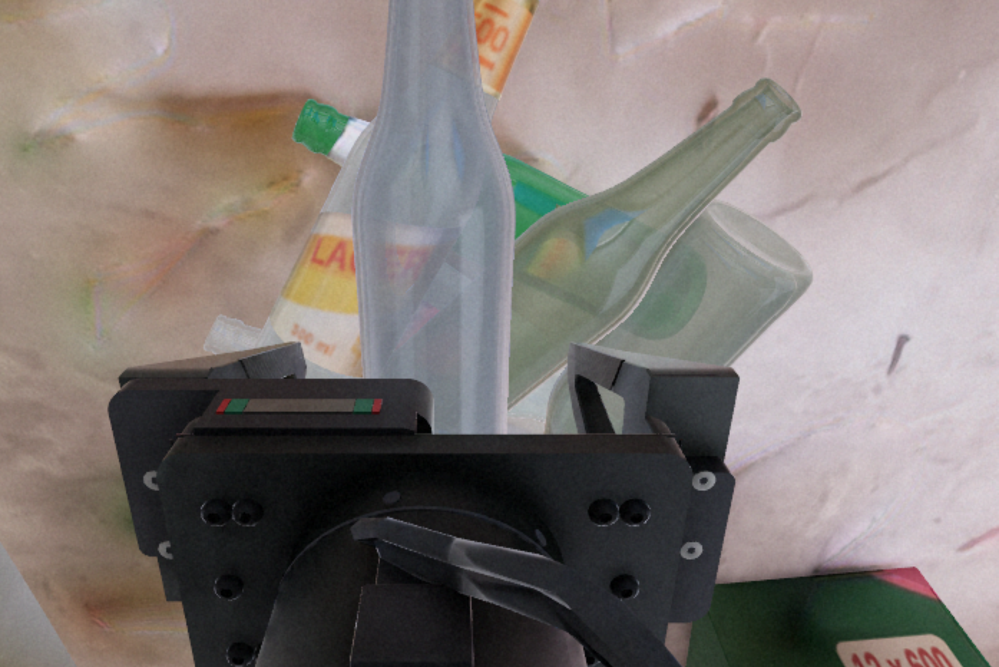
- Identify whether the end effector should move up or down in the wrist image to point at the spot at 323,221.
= up
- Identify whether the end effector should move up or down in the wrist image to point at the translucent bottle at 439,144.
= up
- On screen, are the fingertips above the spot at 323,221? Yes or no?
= no
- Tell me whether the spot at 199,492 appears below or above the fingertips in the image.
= below
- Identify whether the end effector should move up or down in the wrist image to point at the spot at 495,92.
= up
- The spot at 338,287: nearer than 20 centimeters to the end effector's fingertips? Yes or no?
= yes
